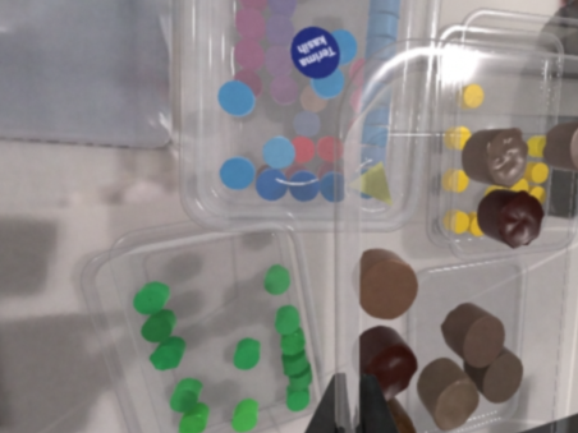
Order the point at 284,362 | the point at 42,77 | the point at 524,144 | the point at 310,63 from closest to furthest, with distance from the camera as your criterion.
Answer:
the point at 524,144 < the point at 310,63 < the point at 42,77 < the point at 284,362

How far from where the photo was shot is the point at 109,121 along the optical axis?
20.2cm

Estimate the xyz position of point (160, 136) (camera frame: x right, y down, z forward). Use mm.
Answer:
(-72, -52, 204)

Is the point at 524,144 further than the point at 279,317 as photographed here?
No

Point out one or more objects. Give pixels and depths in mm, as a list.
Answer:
- brown sweet [509,378]: 90 mm

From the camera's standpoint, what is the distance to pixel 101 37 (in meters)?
0.190

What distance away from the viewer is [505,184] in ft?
0.249

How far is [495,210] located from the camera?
0.080 m

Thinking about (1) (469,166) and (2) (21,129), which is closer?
(1) (469,166)

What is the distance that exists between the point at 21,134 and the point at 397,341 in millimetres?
227

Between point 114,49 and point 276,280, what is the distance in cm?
17.0

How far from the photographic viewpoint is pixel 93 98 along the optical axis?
199 millimetres

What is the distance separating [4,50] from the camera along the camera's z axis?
192mm

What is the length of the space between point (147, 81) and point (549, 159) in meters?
0.212

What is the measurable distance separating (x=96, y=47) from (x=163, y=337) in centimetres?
17.9

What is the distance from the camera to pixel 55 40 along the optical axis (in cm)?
19.0

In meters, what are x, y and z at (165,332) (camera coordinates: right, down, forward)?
(-0.070, 0.072, 0.227)

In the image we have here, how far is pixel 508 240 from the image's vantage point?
8.0cm
